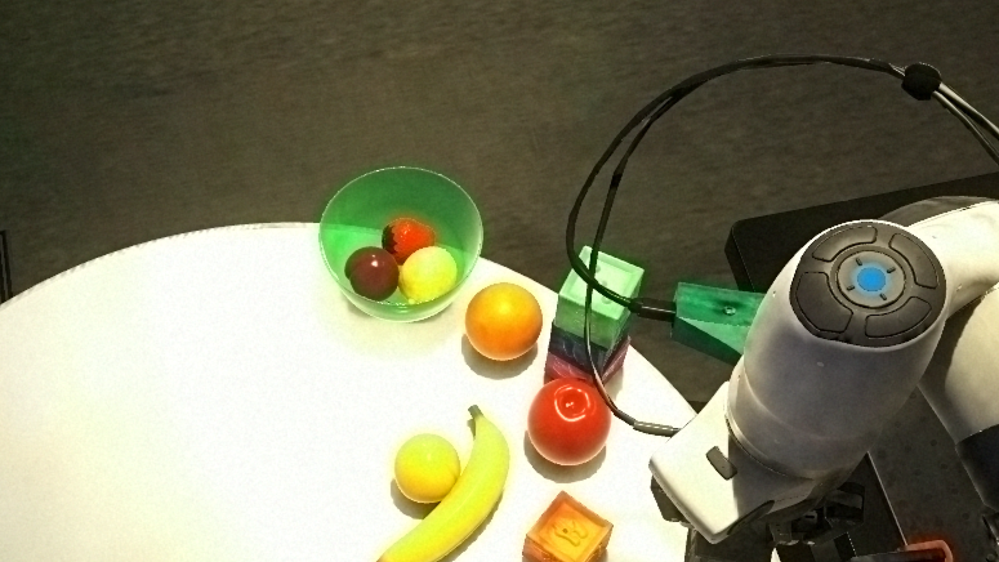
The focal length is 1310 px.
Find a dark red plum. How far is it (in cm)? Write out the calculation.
Location: (370, 276)
Opposite edges: (346, 259), (398, 285)
Size in pixels = sqrt((398 - 346)^2 + (285 - 259)^2) = 58 px
True size: about 5.4 cm
Depth = focal length * true size / size in pixels = 1310 * 5.4 / 58 = 122.0 cm
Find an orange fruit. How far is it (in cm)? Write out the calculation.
Location: (507, 312)
Opposite edges: (464, 320), (542, 320)
Size in pixels = 542 - 464 = 78 px
True size: about 7.1 cm
Depth = focal length * true size / size in pixels = 1310 * 7.1 / 78 = 119.2 cm
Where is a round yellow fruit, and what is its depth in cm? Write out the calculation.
Location: (417, 473)
Opposite edges: (402, 492), (451, 444)
Size in pixels = sqrt((451 - 402)^2 + (492 - 444)^2) = 69 px
True size: about 5.9 cm
Depth = focal length * true size / size in pixels = 1310 * 5.9 / 69 = 112.0 cm
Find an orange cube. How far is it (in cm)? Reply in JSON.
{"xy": [553, 543], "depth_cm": 109.6}
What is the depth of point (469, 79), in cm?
272.3
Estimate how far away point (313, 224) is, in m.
1.304
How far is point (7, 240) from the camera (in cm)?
257.8
